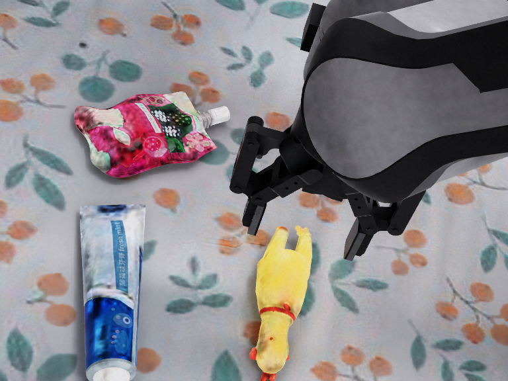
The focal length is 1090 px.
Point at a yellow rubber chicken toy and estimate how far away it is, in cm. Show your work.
Location: (288, 297)
Edges: (257, 300), (302, 306)
Apparent span = √((302 − 257)² + (306 − 300)²) = 45 px
Real span ≈ 3.8 cm
Depth = focal length × real span / apparent span = 1090 × 3.8 / 45 = 92.0 cm
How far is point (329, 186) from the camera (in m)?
0.795
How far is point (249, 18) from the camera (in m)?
1.158
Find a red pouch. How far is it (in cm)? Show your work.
Location: (118, 129)
Edges: (88, 144), (212, 119)
Apparent span = √((212 − 88)² + (144 − 119)²) = 126 px
Real span ≈ 12.2 cm
Depth = focal length × real span / apparent span = 1090 × 12.2 / 126 = 105.5 cm
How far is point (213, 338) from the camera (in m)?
0.897
